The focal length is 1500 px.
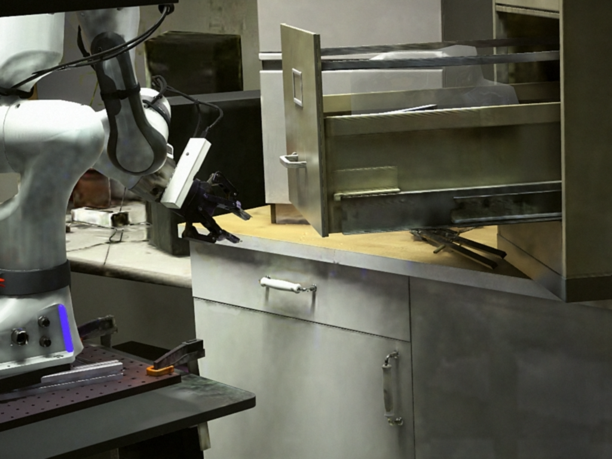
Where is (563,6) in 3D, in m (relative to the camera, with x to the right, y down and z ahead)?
(0.380, -0.329, 2.217)

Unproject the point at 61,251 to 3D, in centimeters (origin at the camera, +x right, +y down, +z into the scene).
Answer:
(-36.9, 3.4, 227.0)

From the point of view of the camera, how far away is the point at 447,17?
9.379 ft

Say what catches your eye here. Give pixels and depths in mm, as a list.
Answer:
- small tripod [436, 235]: 2757 mm

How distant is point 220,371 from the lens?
311.6 cm

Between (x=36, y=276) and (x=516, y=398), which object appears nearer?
(x=36, y=276)

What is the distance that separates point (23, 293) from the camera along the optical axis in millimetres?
2233

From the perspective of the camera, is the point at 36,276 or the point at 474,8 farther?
the point at 474,8

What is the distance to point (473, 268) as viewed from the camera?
2.567 m

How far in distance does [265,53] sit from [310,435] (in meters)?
0.758

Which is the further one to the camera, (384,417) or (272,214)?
(272,214)

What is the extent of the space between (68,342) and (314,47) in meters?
0.576

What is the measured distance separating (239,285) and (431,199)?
0.835 meters

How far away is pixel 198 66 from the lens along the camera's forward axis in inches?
155.72

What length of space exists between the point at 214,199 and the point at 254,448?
0.616m

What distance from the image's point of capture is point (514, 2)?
8.069 ft

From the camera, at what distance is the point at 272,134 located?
9.832ft

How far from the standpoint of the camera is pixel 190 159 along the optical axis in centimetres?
263.4
